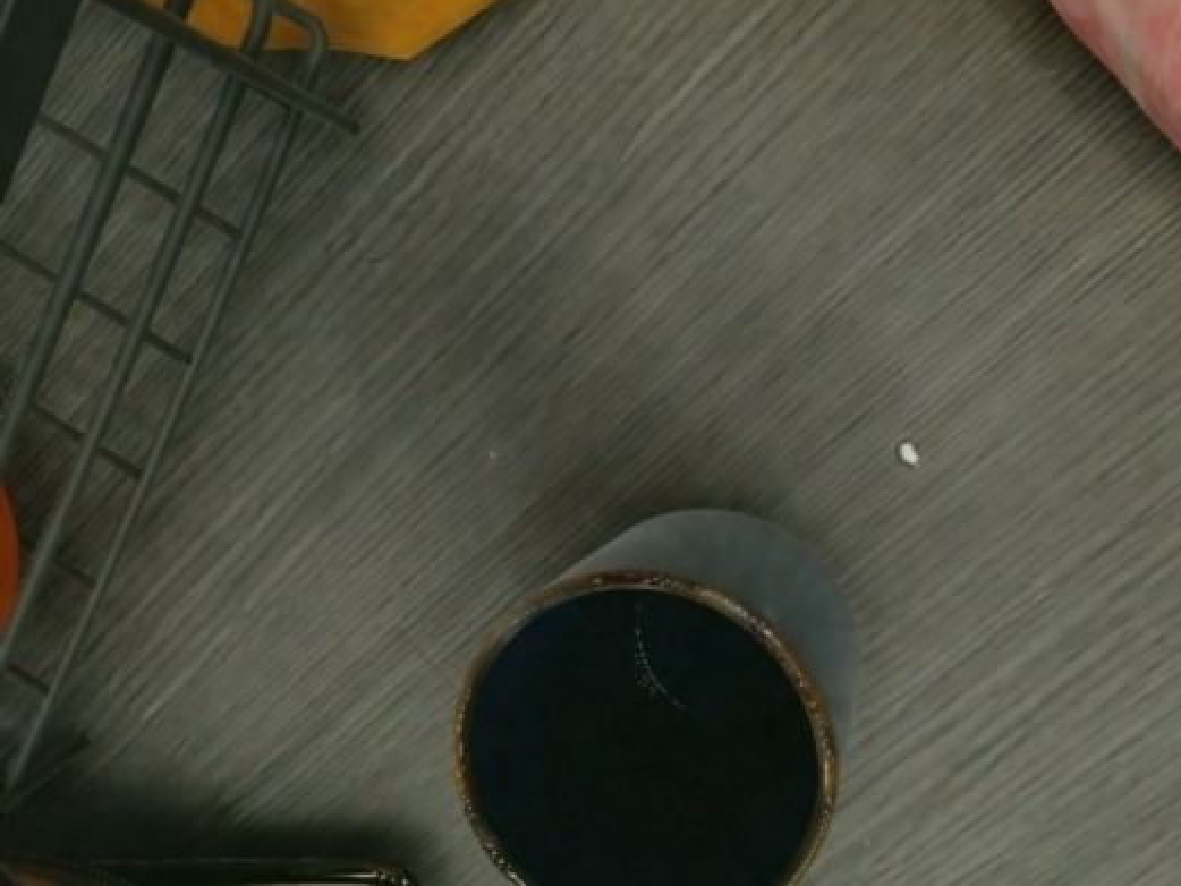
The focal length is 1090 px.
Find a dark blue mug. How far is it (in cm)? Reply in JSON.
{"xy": [647, 746], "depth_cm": 24.0}
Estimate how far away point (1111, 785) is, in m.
0.244
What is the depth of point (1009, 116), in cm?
22.4
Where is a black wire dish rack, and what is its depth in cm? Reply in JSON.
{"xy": [23, 14], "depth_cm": 13.3}
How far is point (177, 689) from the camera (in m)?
0.283
